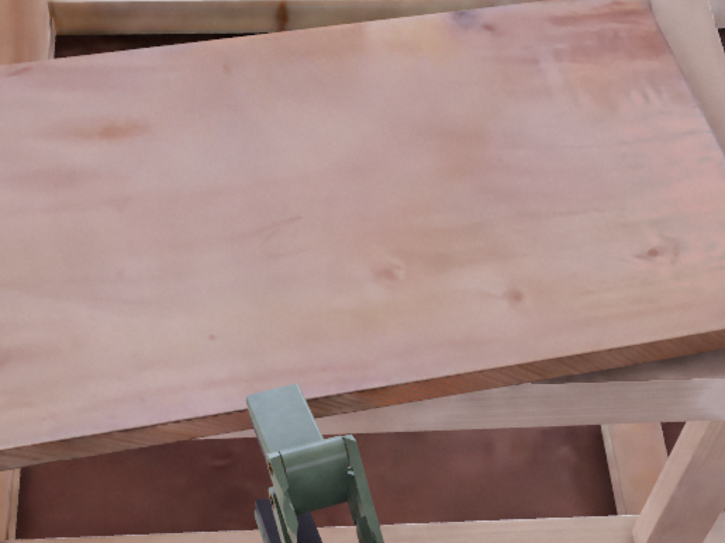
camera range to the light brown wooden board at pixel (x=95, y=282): 672 mm
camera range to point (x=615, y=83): 776 mm
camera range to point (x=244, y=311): 664 mm
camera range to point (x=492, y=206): 714 mm
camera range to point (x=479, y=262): 690 mm
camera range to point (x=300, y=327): 660 mm
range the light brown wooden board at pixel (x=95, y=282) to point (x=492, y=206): 208 mm
